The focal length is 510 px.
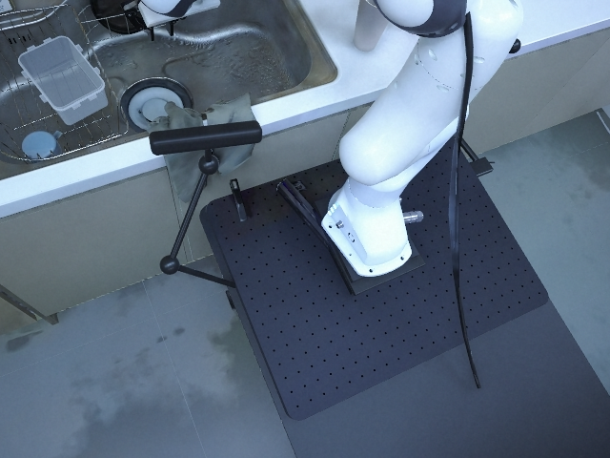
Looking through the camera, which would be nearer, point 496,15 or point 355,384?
point 496,15

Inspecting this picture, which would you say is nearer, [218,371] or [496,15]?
[496,15]

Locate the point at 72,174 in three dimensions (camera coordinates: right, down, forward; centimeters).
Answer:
(-47.2, -11.1, 103.4)

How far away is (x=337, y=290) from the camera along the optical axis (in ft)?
3.732

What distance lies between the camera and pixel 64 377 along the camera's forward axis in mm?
1669

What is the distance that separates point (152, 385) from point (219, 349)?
24.5 centimetres

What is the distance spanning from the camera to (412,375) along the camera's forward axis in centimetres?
110.1

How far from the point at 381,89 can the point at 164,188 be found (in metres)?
0.577

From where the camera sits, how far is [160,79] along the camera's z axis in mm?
1404

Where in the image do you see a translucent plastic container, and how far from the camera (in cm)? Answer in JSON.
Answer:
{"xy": [76, 97], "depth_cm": 122.9}

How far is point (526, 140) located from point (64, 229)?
77.97 inches

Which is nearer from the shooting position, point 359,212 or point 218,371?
point 359,212

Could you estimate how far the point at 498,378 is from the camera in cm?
112.5

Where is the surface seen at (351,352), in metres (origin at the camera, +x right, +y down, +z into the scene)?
(0.099, 0.264, 1.088)

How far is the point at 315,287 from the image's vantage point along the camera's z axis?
3.717ft

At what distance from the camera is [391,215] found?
1056 millimetres

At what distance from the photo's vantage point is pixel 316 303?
44.05 inches

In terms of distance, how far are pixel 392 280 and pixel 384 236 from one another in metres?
0.150
